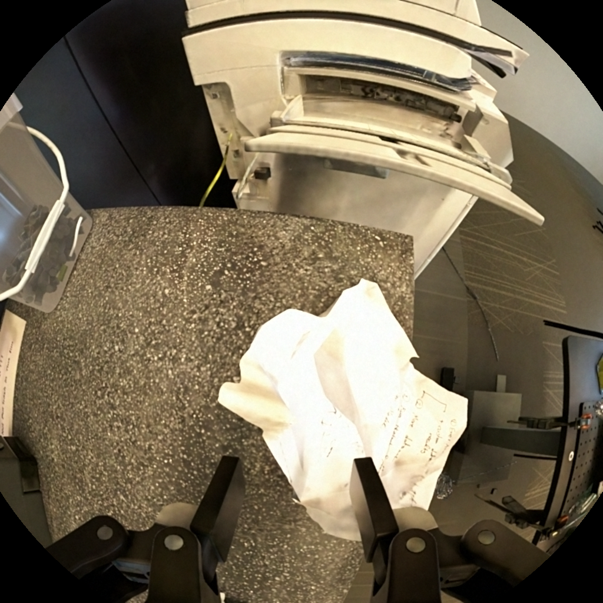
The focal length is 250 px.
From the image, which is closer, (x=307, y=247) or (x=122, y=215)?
(x=307, y=247)

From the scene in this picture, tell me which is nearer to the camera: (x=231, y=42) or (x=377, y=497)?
(x=377, y=497)

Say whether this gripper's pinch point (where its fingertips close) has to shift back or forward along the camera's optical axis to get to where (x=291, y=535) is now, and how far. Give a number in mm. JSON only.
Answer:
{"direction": "forward", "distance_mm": 49}

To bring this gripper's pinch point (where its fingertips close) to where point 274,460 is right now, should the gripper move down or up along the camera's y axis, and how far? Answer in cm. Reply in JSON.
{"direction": "down", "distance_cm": 5.0}

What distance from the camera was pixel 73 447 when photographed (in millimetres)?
146

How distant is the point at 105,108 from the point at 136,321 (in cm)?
56.6

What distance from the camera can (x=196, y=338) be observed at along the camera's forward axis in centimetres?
18.7

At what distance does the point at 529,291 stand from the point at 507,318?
1.109 ft

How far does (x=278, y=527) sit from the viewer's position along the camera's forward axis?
0.434ft

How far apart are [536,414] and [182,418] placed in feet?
5.480

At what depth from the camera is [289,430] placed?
7.5cm

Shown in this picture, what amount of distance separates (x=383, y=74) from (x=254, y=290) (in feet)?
1.416

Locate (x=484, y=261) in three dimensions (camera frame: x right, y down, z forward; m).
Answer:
(1.094, -0.241, 1.168)

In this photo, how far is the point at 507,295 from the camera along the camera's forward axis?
1088mm

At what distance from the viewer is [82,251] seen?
22.9 cm

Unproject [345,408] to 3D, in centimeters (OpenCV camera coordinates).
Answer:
(2.4, 5.7, 12.2)

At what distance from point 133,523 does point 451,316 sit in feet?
4.298

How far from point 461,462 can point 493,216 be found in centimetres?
155.9

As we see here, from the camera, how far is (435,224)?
0.603 metres

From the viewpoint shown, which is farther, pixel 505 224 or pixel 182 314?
pixel 505 224

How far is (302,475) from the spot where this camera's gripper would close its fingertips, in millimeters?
4

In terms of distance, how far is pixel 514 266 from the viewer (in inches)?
45.42

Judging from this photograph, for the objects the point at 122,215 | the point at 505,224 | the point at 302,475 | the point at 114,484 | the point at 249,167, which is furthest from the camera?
the point at 505,224

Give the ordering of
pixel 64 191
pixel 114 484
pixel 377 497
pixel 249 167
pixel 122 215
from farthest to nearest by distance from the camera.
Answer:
1. pixel 249 167
2. pixel 122 215
3. pixel 64 191
4. pixel 114 484
5. pixel 377 497

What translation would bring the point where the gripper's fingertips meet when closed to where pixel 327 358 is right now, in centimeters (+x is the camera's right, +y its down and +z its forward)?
(1.8, -3.2, 6.8)

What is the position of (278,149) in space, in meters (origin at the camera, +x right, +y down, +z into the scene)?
(-0.019, -0.124, 0.174)

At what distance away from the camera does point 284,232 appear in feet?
0.722
